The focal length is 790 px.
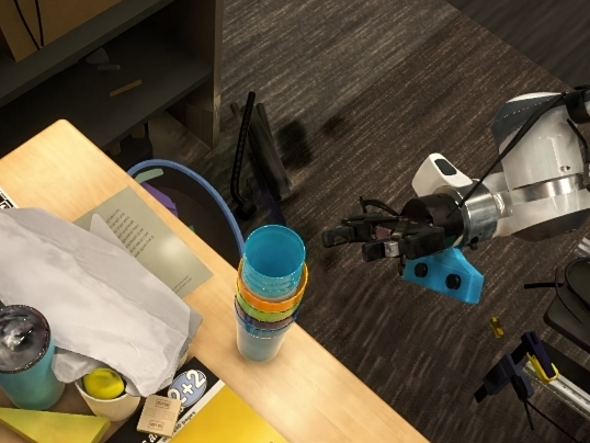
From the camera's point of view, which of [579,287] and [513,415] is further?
[513,415]

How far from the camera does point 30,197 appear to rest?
4.153ft

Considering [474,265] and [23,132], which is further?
[474,265]

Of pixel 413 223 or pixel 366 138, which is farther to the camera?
pixel 366 138

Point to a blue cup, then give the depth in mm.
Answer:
(270, 260), 1022 mm

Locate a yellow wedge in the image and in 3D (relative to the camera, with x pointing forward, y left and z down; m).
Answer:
(53, 436), at (1.046, 0.319, 0.284)

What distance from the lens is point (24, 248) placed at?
109.6 centimetres

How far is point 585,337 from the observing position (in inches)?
51.20

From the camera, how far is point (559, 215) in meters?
0.953

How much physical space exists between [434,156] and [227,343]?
1.365ft

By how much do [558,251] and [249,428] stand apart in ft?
5.618

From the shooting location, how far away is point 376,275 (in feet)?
7.957

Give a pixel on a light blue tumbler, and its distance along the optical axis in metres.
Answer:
(29,377), 0.972 metres

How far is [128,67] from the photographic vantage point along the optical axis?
7.233 feet

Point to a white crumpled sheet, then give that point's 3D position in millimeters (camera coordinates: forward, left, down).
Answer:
(68, 293), at (1067, 305, 97)

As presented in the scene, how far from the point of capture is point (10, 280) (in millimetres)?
1064

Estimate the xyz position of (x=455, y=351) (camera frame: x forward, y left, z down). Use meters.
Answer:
(2.321, -0.474, 0.383)

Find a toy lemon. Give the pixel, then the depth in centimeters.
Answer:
[99, 379], 99.4 centimeters

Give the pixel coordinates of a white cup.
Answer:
(121,409)

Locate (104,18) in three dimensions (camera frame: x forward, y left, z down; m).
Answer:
(1.790, 0.433, -0.463)

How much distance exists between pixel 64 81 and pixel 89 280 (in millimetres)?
1212

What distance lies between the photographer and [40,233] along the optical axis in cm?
111.7

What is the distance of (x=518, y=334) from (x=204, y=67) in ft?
4.006
